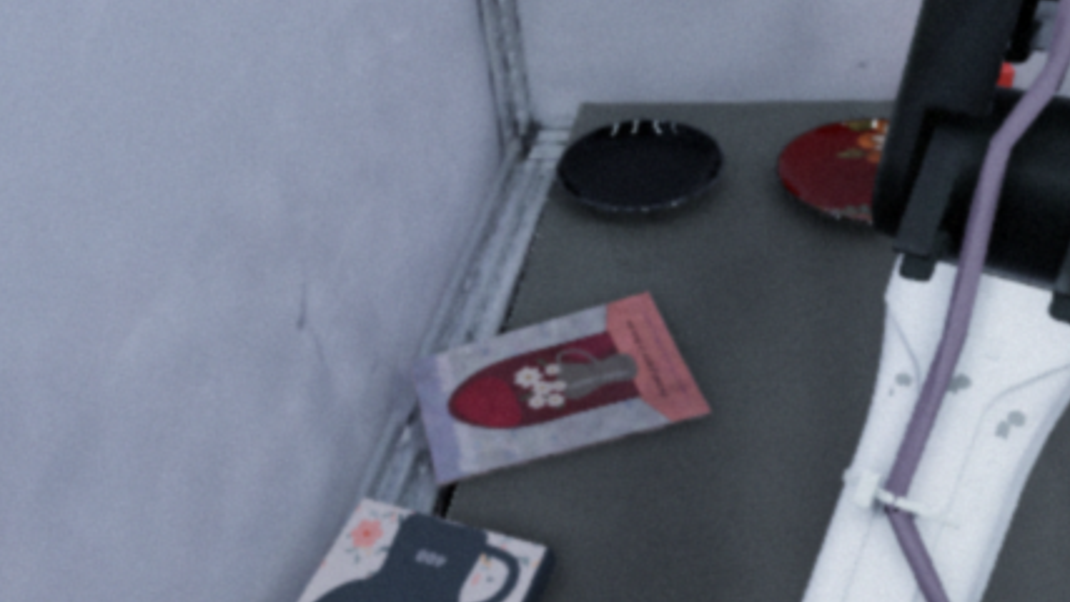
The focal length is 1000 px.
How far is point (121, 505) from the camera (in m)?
0.509
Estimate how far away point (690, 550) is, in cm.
61.1
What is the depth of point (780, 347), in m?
0.731
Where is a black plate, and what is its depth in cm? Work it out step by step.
Location: (677, 159)
Endpoints: (556, 168), (723, 168)
Apparent size = 723 - 556 = 167 px
True size ≈ 15.0 cm
Depth = focal length × true size / apparent size = 1000 × 15.0 / 167 = 89.8 cm
